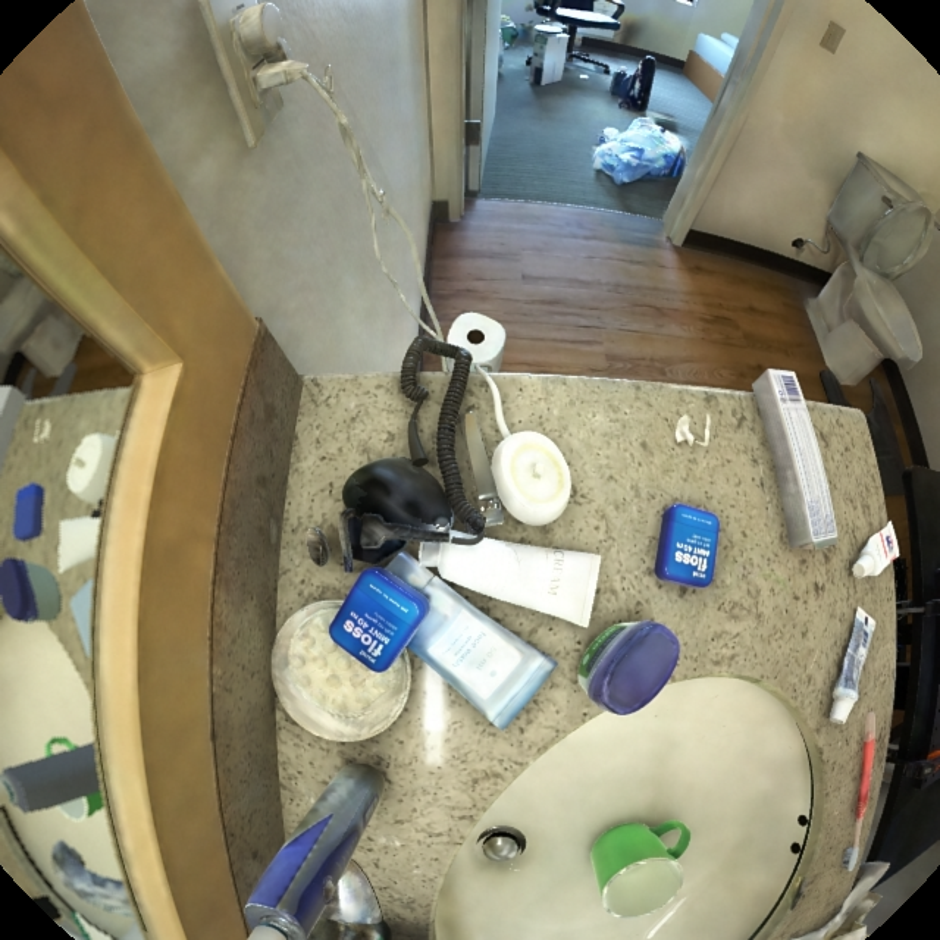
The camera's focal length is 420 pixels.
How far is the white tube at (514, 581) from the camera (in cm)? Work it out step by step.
Actual span ≈ 3.4 cm
Edge pixels: (511, 602), (522, 545)
Apparent span = √((522 − 511)² + (602 − 545)²) = 58 px
Distance from the camera = focal length × actual span ÷ apparent span = 420 × 3.4 ÷ 58 = 24.6 cm
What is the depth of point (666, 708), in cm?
31.5
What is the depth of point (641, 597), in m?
0.256
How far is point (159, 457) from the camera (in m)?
0.139
